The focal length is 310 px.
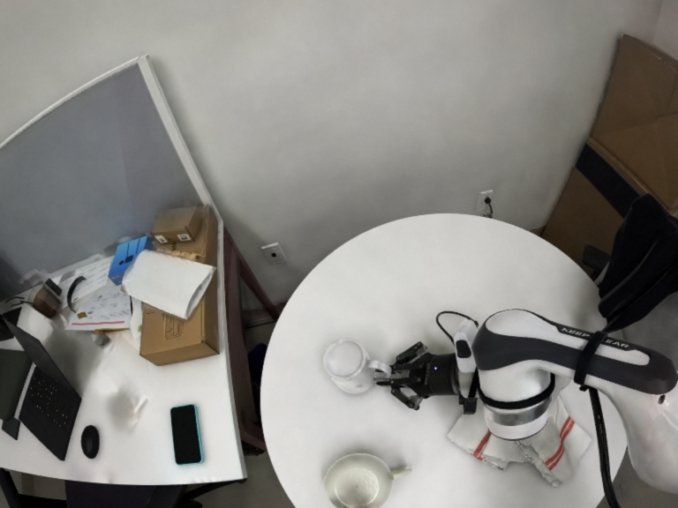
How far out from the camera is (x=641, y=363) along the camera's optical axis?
17.4 cm

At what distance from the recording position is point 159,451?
0.52 meters

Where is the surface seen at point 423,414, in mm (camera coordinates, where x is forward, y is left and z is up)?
(538, -165, -316)

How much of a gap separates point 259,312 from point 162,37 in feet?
4.10

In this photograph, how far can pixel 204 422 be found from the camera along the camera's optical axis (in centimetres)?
56.1

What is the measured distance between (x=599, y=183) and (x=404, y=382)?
1.35m

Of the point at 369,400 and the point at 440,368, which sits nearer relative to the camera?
the point at 440,368

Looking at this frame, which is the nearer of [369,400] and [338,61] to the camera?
[369,400]

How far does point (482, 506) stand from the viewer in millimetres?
403

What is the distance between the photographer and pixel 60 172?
2.009 ft

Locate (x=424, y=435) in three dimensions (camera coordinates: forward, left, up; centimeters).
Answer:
(51.3, -16.4, -34.9)

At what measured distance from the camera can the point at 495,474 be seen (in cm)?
43.9

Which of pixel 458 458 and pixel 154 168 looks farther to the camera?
pixel 154 168

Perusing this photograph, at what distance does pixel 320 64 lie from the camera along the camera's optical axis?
687mm

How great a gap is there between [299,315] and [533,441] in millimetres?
581

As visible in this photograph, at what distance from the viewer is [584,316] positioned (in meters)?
0.60

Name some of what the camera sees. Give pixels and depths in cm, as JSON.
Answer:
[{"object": "white envelope", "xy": [173, 291], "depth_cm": 66.2}, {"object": "white mug", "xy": [357, 370], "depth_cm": 50.7}, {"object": "laptop", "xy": [49, 408], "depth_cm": 54.6}, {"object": "large brown cardboard box", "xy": [162, 330], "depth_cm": 62.0}, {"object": "cream mug", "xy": [365, 487], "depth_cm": 38.8}]

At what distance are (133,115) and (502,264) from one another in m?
1.01
